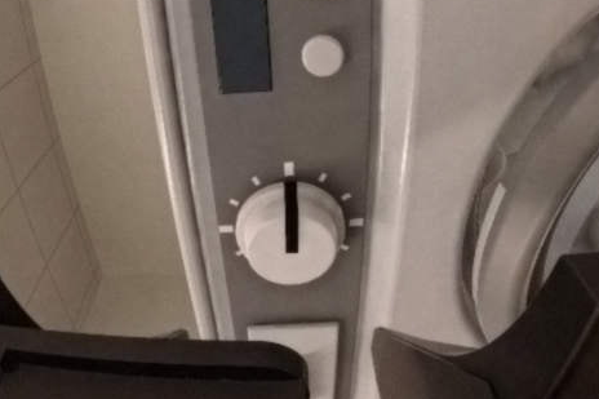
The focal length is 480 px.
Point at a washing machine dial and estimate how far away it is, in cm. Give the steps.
Pixel: (279, 234)
Edges: (236, 232), (344, 232)
Apparent size = 344 − 236 = 108 px
Physical size ≈ 4.8 cm
Distance = focal length × physical size ÷ apparent size = 480 × 4.8 ÷ 108 = 21.3 cm
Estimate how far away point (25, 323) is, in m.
0.062
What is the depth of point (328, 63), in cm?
17.6
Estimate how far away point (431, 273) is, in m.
0.215
